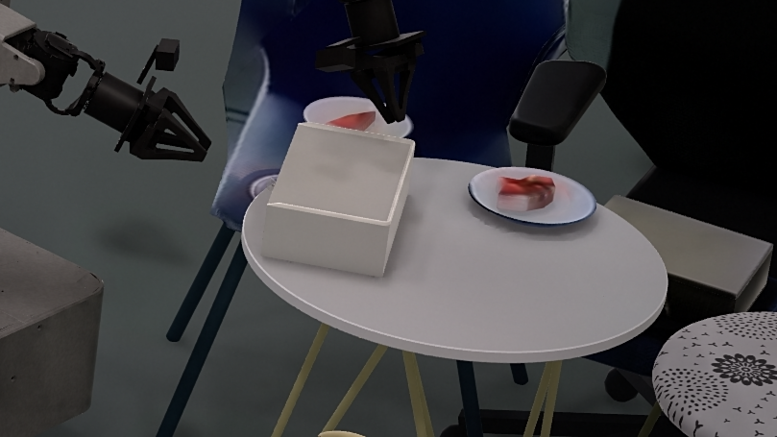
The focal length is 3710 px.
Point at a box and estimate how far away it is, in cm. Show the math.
Location: (311, 220)
Endpoints: (266, 185), (402, 209)
Apparent size = √((402 - 266)² + (209 - 185)²) = 138 px
Physical size ≈ 16.8 cm
Distance = focal length × physical size / apparent size = 3710 × 16.8 / 138 = 451.7 cm
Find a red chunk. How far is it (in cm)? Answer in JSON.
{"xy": [531, 197], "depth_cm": 455.7}
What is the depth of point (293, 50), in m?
5.371
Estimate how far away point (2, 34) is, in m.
4.464
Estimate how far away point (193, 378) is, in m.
5.146
